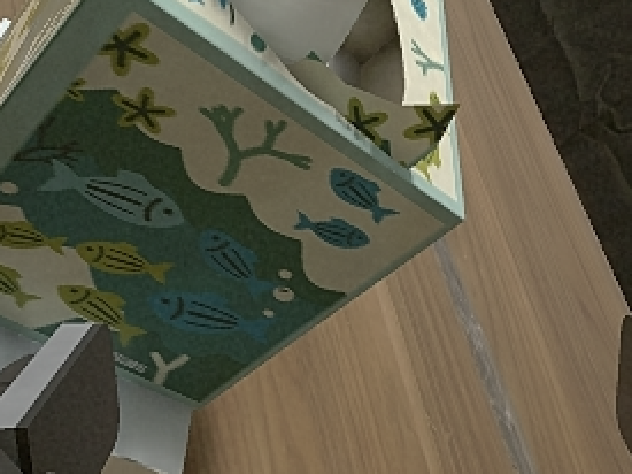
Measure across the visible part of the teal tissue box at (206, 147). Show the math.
Real span ≈ 13.7 cm
Endpoints: (15, 16), (389, 273)
Span in pixels = √((389 - 15)² + (273 - 16)²) = 454 px
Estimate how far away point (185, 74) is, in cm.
20.4
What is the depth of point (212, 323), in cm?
27.2
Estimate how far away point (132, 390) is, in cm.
29.1
